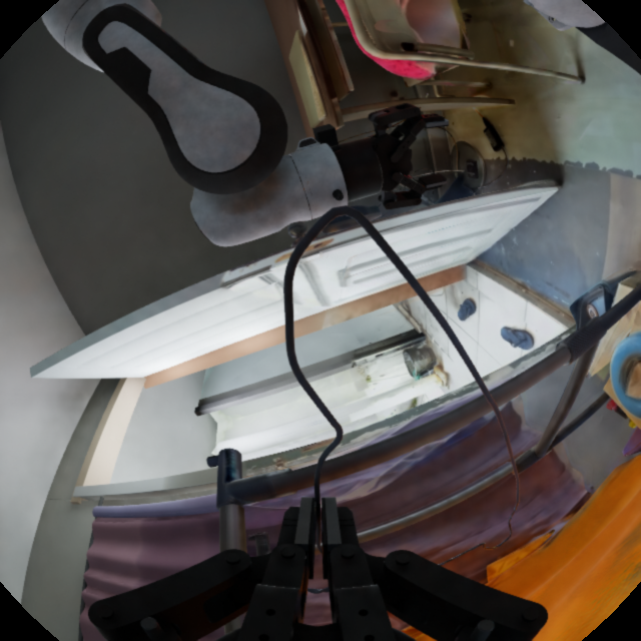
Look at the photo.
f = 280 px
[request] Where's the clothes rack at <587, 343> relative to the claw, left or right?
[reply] right
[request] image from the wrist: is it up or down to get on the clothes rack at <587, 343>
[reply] up
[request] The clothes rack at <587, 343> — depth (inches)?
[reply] 8.3 in
